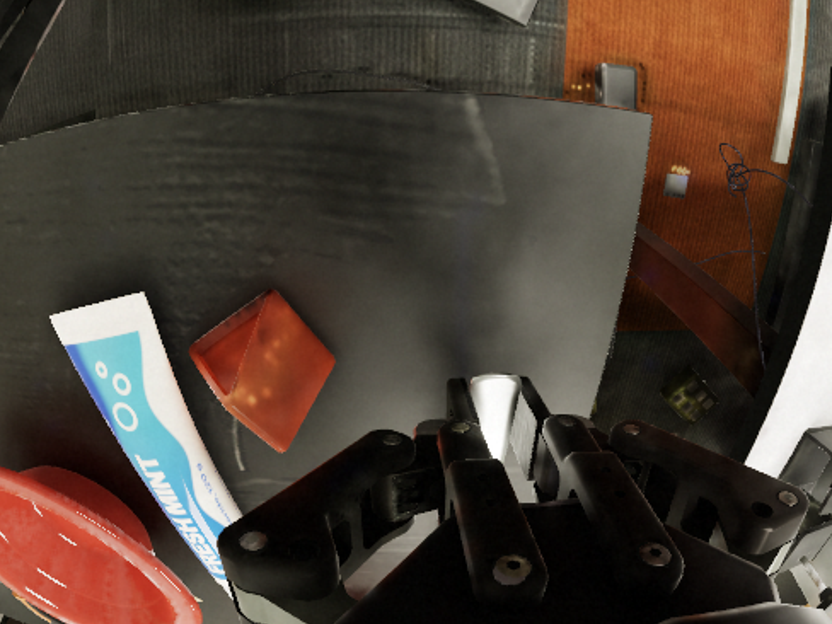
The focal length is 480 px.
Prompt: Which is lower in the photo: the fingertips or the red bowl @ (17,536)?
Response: The red bowl @ (17,536) is lower in the photo.

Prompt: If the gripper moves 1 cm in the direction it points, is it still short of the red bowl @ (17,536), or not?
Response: Yep

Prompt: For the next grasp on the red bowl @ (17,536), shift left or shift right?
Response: It's left for the red bowl @ (17,536).

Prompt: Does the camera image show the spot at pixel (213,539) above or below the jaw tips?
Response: In the camera image, the spot at pixel (213,539) is below the jaw tips.

